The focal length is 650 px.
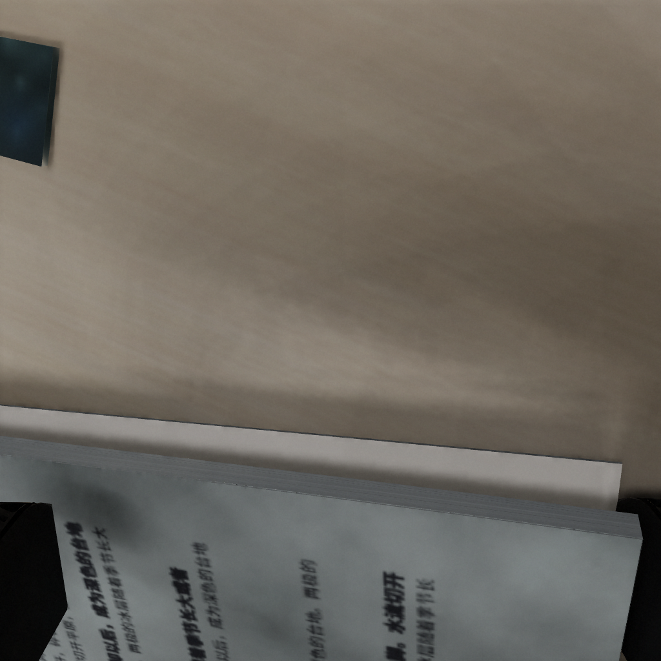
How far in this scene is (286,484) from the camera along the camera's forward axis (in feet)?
0.358

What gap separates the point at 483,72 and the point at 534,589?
0.080m

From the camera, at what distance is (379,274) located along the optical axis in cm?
10.9

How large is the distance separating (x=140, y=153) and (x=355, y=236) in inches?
1.57

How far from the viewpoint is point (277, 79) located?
102 millimetres

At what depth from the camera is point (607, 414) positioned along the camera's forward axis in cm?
10.9

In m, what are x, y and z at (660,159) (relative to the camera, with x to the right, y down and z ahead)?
(0.047, -0.025, 0.093)

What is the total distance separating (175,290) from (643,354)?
81 millimetres

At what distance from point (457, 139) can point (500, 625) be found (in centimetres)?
8.0

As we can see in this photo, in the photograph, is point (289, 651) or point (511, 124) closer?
point (511, 124)

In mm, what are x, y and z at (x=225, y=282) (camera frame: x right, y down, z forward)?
(-19, -9, 117)

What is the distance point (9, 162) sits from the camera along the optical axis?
0.388 ft

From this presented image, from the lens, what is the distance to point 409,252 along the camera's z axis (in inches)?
4.21

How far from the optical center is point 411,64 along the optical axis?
0.317 ft

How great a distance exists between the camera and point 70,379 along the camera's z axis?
13.3cm

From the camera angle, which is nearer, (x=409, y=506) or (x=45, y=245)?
(x=409, y=506)

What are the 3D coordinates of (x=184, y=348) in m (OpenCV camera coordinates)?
(-0.028, 0.004, 0.124)

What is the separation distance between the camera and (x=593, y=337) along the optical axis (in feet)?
0.344

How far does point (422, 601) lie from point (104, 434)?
0.233 ft

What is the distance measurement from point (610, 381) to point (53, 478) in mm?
100

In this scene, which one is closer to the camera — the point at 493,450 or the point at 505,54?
the point at 505,54
